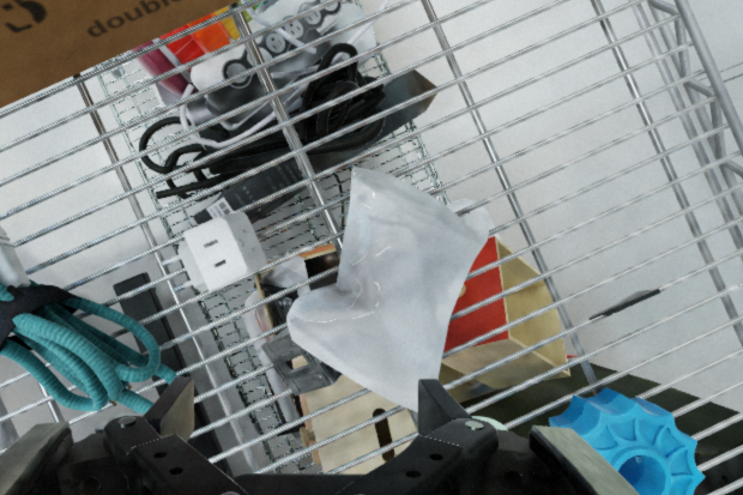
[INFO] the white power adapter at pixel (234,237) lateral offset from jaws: 4.3 centimetres to the left
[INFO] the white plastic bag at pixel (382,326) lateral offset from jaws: 4.0 centimetres to the right
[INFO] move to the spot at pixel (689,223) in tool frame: 25.5 centimetres to the right, 7.1 centimetres up, 11.9 centimetres forward
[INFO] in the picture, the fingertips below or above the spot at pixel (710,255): below
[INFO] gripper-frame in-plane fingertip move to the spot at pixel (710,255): 26.7 centimetres to the right, 4.9 centimetres up
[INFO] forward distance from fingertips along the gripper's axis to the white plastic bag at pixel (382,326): 5.9 centimetres
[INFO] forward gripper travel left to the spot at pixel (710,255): 11.6 centimetres
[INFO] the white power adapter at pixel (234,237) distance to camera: 25.5 centimetres
